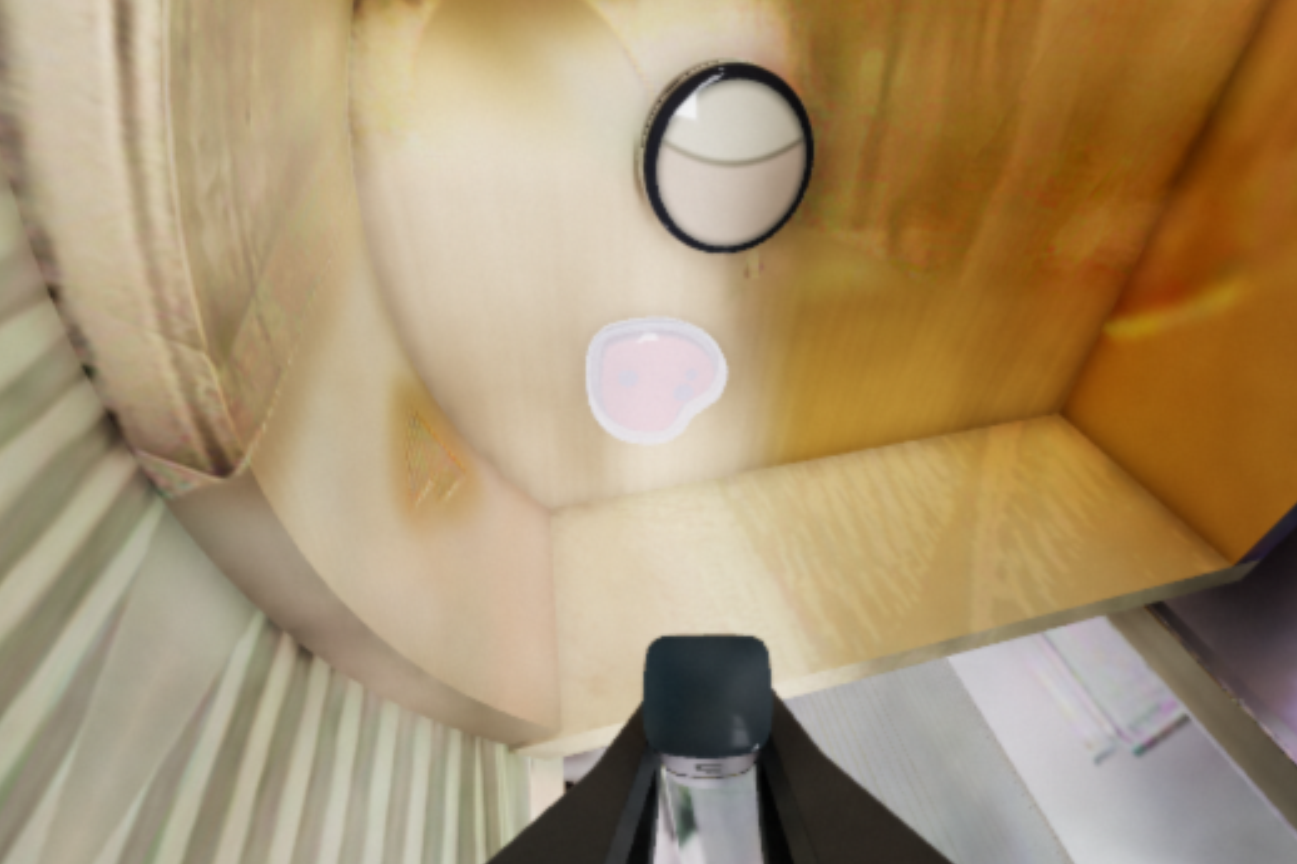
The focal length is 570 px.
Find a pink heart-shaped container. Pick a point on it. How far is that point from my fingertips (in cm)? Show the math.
Where the fingertips would meet: pixel (707, 712), depth ≈ 12.6 cm
Pink heart-shaped container: pixel (664, 384), depth ≈ 21.3 cm
Forward = object depth - fingertip depth = 21.3 - 12.6 = 8.7 cm
Right of the fingertips ≈ -1.6 cm
Down from the fingertips ≈ -8.2 cm
Straight-line distance = √(forward² + right² + down²) = √(8.7² + (-1.6)² + (-8.2)²) = 12.1 cm
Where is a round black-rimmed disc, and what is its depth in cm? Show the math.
Pixel: (699, 174)
Opposite edges: (638, 156), (813, 156)
Apparent span = 813 - 638 = 175 px
Real span ≈ 5.2 cm
Depth = focal length · real span / apparent span = 570 · 5.2 / 175 = 16.9 cm
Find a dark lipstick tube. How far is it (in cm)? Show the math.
Pixel: (707, 737)
Opposite edges: (643, 711), (773, 711)
Apparent span = 773 - 643 = 130 px
Real span ≈ 2.1 cm
Depth = focal length · real span / apparent span = 570 · 2.1 / 130 = 9.2 cm
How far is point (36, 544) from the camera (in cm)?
7.2
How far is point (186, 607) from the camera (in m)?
0.099
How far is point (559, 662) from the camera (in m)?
0.204
